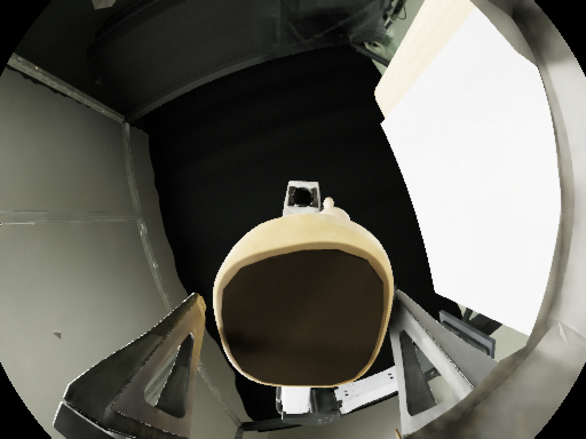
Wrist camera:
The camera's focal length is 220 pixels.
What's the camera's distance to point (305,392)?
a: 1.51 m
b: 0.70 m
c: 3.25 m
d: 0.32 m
d: 0.32 m
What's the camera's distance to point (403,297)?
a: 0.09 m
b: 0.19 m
a: 0.09 m
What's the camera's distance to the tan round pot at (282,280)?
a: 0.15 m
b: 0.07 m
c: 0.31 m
b: 0.07 m
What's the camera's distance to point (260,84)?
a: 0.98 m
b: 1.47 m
b: 1.47 m
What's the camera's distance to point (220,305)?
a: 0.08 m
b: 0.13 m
a: 0.08 m
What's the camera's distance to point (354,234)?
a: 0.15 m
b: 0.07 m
b: 0.07 m
